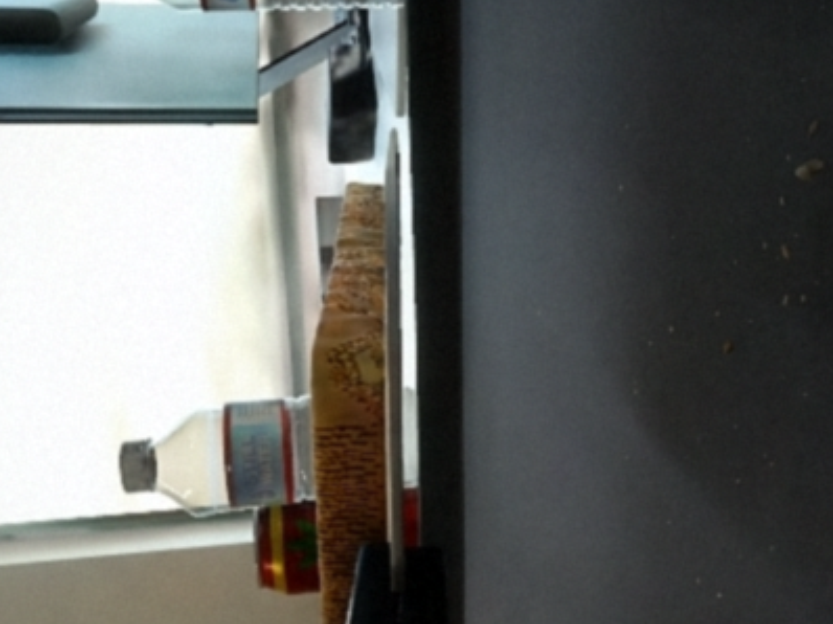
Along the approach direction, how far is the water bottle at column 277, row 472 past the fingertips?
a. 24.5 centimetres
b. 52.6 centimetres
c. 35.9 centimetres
c.
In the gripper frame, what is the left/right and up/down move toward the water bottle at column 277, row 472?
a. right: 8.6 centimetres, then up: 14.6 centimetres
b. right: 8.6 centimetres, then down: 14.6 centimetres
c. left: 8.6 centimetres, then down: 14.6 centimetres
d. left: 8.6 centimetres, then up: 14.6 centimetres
c.
